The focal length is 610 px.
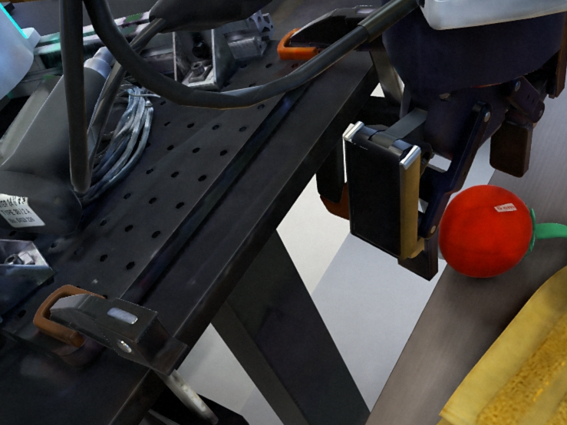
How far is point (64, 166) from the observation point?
15.48 inches

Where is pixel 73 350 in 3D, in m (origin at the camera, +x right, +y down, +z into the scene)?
(-0.110, 0.072, 0.319)

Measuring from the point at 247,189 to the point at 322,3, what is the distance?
0.801ft

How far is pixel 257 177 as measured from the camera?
0.395 metres

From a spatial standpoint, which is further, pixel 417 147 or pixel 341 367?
pixel 341 367

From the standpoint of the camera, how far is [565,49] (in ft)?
1.033

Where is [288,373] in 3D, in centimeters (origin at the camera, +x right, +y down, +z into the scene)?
(0.4, 14.3, 54.0)

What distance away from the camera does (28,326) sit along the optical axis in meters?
0.347

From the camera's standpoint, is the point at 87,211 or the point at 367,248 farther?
the point at 367,248

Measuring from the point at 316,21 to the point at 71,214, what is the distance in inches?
8.55

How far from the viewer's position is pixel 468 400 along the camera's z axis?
0.287 metres

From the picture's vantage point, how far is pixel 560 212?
37.5 cm

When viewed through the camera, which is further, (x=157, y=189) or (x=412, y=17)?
(x=157, y=189)

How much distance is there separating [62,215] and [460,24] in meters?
0.285

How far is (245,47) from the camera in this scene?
19.06 inches

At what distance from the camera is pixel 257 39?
0.485 m

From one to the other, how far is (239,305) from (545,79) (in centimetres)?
26.8
